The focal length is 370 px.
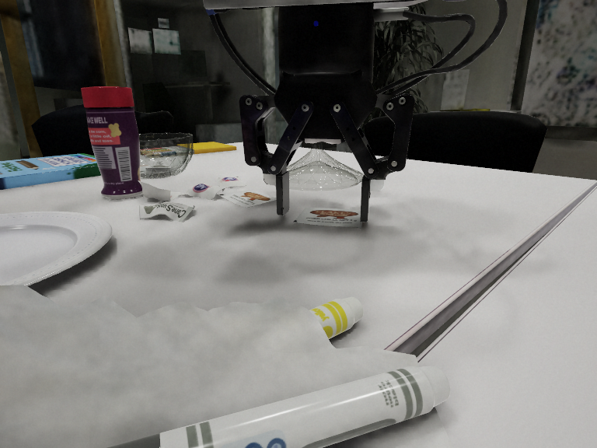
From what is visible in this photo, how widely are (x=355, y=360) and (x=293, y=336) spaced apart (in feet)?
0.087

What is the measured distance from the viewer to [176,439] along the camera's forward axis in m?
0.096

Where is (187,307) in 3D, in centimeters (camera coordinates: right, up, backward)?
(-4.3, -3.3, -14.5)

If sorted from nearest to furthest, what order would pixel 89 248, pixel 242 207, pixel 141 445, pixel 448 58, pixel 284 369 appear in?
pixel 141 445, pixel 284 369, pixel 89 248, pixel 448 58, pixel 242 207

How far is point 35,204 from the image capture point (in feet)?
1.347

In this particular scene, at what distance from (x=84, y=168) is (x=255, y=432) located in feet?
1.810

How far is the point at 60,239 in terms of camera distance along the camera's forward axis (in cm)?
29.7

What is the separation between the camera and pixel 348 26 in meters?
0.259

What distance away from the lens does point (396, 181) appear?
493 mm

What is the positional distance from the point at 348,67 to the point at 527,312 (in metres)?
0.194

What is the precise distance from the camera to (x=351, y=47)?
26.4 cm

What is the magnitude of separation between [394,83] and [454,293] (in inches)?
8.92

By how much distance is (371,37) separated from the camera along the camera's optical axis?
0.277 meters

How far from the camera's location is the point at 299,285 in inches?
8.73

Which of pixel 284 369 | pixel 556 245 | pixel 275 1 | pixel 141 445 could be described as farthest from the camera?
pixel 556 245

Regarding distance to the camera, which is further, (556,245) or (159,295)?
(556,245)

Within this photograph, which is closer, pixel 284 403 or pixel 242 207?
pixel 284 403

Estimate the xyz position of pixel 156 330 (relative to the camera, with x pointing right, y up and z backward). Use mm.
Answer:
(-51, -38, -134)

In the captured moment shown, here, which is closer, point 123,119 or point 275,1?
point 275,1

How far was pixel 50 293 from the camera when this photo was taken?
0.713 ft

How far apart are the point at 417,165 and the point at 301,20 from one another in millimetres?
401

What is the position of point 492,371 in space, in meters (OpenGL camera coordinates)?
(0.078, -0.060, -0.150)

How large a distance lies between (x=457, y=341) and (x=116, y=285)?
0.630ft
